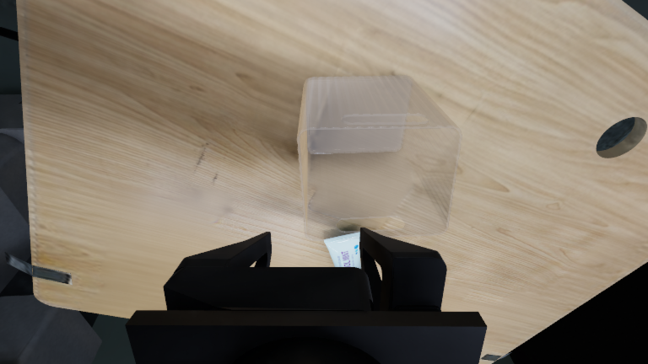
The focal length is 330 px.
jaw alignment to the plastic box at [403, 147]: right: 3.3 inches, up: 0.8 inches
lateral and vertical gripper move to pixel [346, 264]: right: 1.3 inches, down: 5.4 inches
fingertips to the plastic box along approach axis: 5.7 inches
